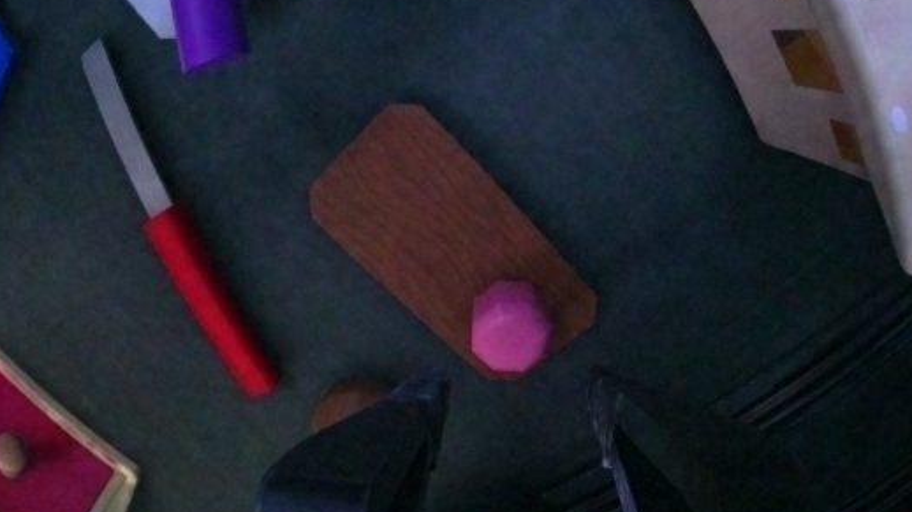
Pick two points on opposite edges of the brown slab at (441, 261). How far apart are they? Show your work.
Real size ≈ 5.7 cm
Edges: (401, 302), (510, 193)
Size in the image = √((510 − 401)² + (302 − 193)²) = 154 px
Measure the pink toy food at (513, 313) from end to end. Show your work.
Real size ≈ 3.1 cm
Edges: (513, 281), (513, 370)
Size in the image = 370 − 281 = 89 px
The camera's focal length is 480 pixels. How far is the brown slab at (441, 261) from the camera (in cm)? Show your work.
Distance from the camera = focal length × real size ÷ size in the image = 480 × 5.7 ÷ 154 = 17.8 cm
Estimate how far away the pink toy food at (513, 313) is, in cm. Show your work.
Distance from the camera = focal length × real size ÷ size in the image = 480 × 3.1 ÷ 89 = 16.7 cm
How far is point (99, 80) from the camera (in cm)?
12.7
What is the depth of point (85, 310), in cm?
18.5
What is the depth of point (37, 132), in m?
0.14
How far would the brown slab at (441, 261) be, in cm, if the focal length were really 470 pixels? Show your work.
Distance from the camera = focal length × real size ÷ size in the image = 470 × 5.7 ÷ 154 = 17.4 cm
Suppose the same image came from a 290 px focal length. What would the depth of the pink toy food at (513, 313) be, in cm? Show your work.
Distance from the camera = focal length × real size ÷ size in the image = 290 × 3.1 ÷ 89 = 10.1 cm
